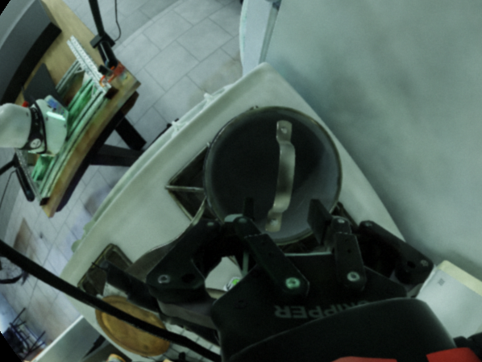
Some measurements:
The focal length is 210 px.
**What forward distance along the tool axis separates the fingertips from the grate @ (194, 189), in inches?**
about 5.7 inches

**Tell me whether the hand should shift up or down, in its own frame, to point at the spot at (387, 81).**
up

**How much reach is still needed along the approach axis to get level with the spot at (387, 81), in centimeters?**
about 6.1 centimeters

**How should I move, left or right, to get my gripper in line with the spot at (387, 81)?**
right

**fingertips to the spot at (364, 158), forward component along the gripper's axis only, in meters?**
about 0.211 meters

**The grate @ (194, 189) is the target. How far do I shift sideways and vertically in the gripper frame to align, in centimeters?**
left: 10.9 centimeters; down: 3.7 centimeters

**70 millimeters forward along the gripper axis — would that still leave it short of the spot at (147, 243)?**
yes

